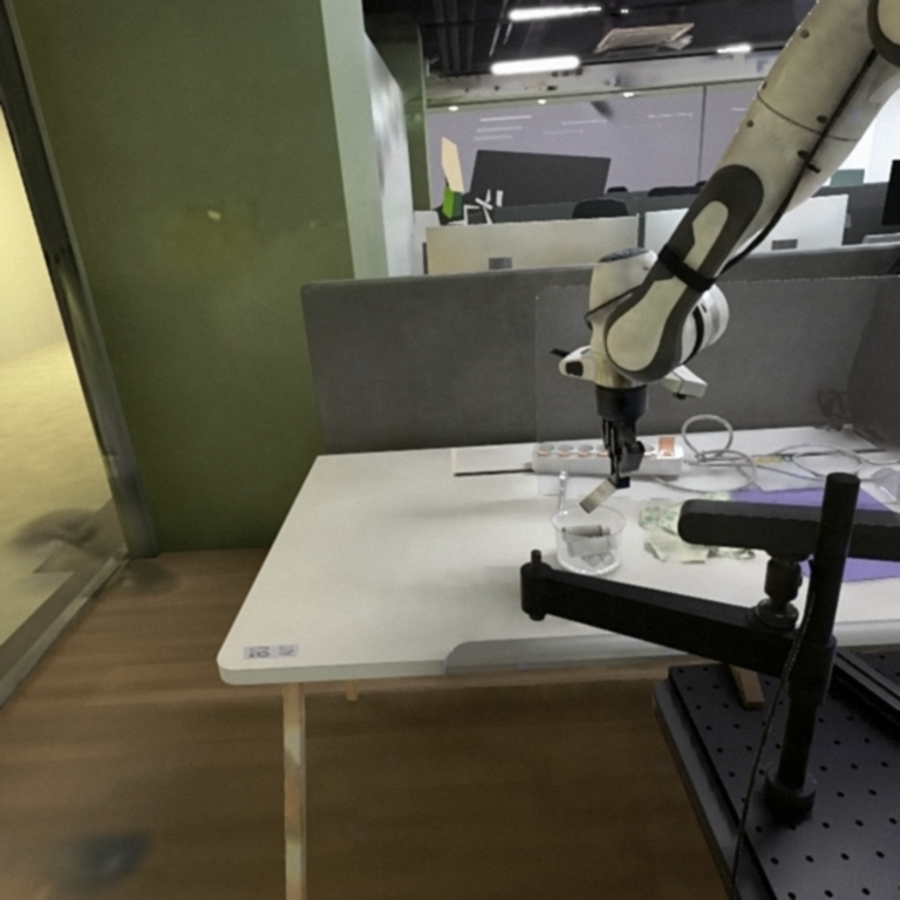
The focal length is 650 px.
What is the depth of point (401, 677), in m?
1.884
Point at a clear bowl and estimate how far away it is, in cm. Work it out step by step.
Position in the image: (601, 560)
Edge pixels: (555, 538), (622, 541)
Apparent size = √((622 - 555)² + (541 - 538)²) = 67 px
Physical size ≈ 10.3 cm
Depth = focal length × physical size / apparent size = 650 × 10.3 / 67 = 99.9 cm
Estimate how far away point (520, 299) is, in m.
1.486
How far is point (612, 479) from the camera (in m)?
1.020
